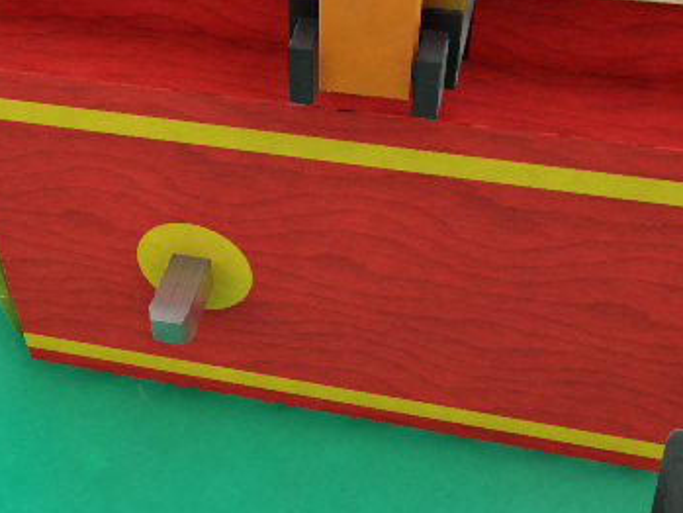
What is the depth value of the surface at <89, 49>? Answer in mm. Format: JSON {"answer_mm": 238}
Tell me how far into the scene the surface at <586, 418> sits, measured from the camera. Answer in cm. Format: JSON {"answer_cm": 27.6}
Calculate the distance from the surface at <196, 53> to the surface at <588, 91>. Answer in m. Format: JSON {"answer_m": 0.084}
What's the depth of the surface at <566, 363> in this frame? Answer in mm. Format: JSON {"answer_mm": 263}
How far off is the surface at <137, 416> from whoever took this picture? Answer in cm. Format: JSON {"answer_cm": 29.5}
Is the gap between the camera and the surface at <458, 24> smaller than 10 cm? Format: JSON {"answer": false}
